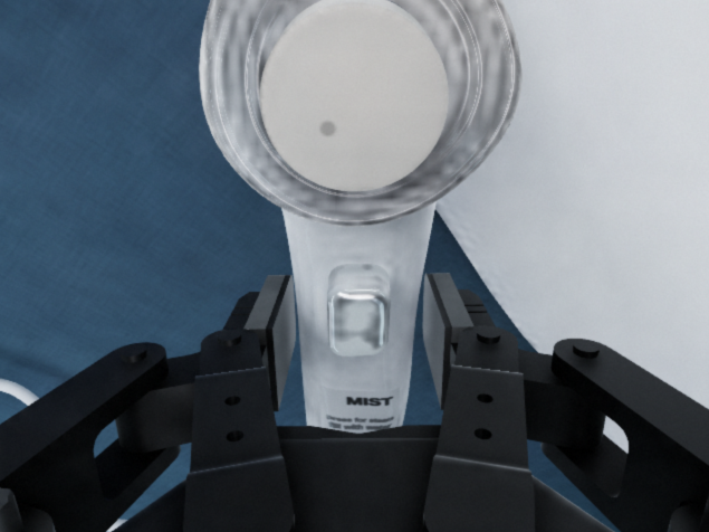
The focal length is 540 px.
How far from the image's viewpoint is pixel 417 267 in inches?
5.12

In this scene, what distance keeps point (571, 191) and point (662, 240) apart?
60 mm

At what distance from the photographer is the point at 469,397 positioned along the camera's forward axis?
0.279ft

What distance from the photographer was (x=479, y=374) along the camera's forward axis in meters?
0.091

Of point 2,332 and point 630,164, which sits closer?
point 630,164

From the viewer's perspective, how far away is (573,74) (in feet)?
0.730

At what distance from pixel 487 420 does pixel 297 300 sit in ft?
0.225

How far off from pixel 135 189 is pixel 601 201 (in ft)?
0.720

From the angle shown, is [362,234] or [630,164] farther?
[630,164]

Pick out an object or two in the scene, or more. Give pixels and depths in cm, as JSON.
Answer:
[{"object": "white steamer power cord", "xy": [22, 395], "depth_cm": 28.8}]

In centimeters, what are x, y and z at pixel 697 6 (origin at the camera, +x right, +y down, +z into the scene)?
(13.2, -10.0, 20.8)

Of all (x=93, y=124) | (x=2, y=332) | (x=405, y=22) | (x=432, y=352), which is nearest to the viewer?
(x=405, y=22)

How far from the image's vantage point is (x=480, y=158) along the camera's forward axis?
0.320ft

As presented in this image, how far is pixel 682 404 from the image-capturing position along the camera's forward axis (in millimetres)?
91

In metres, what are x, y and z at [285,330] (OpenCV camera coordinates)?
(-0.018, 0.017, 0.141)

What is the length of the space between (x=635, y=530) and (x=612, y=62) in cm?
18.9

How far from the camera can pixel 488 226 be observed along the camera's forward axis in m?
0.264

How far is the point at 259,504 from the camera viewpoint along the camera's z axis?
0.202 feet
